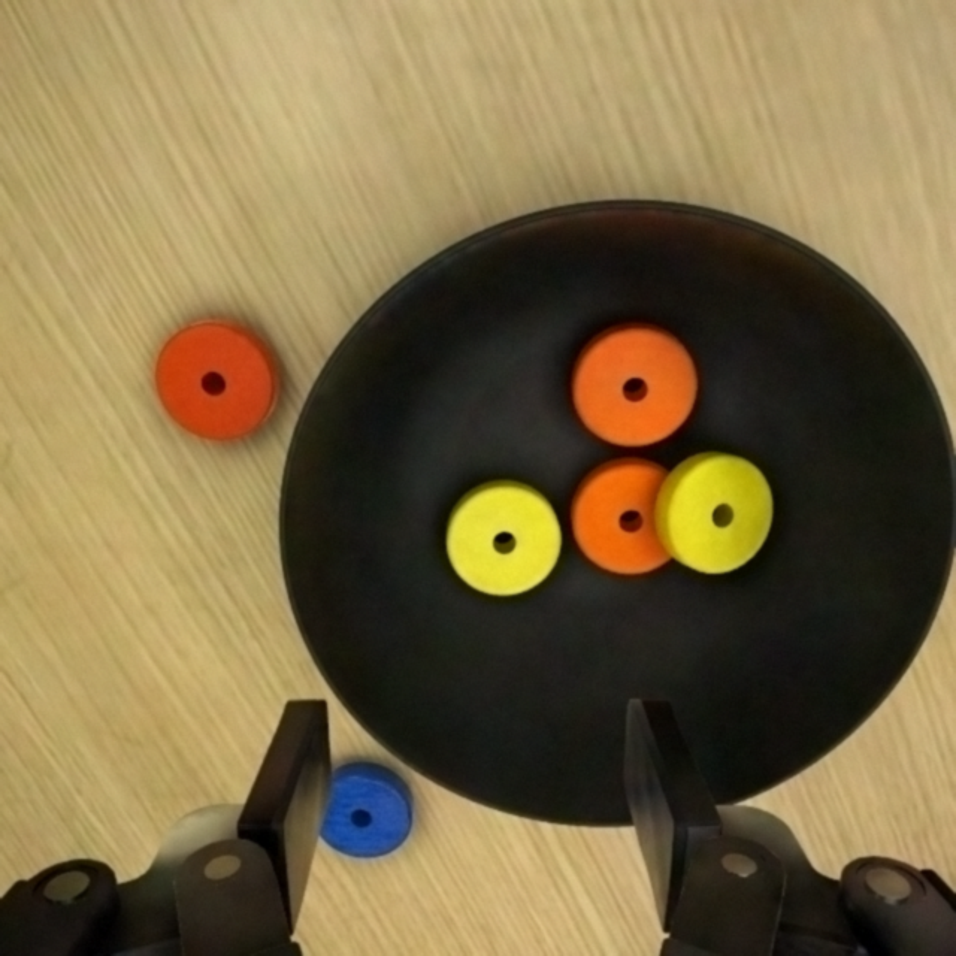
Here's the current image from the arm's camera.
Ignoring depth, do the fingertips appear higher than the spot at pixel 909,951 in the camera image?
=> Yes.
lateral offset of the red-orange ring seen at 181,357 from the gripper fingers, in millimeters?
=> Approximately 92 mm left.
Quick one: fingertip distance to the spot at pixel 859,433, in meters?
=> Estimated at 0.144 m.
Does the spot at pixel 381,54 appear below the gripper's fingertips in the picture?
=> No.
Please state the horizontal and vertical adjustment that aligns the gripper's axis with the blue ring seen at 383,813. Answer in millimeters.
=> It's 35 mm left and 119 mm down.
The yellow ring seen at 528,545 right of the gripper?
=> Yes
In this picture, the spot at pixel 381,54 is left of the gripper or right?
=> Left.
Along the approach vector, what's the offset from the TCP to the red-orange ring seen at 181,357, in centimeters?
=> I'd say 12.0 cm.
